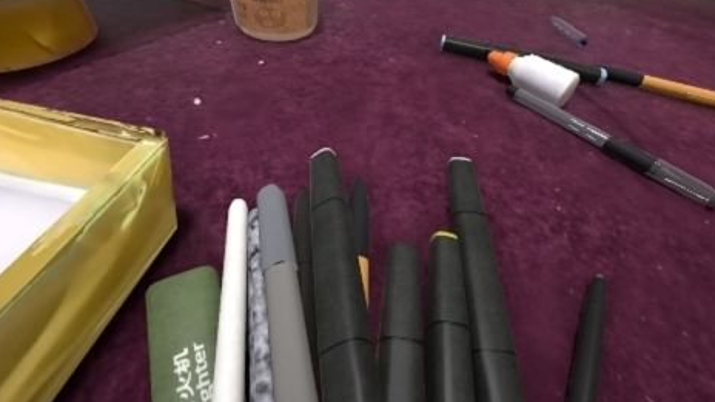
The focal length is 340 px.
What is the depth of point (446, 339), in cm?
11.2
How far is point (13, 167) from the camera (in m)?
0.138
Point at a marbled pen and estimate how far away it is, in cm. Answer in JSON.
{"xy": [259, 350], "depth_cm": 10.6}
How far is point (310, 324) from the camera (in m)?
0.117
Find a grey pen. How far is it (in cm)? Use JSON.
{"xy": [288, 378], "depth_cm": 9.5}
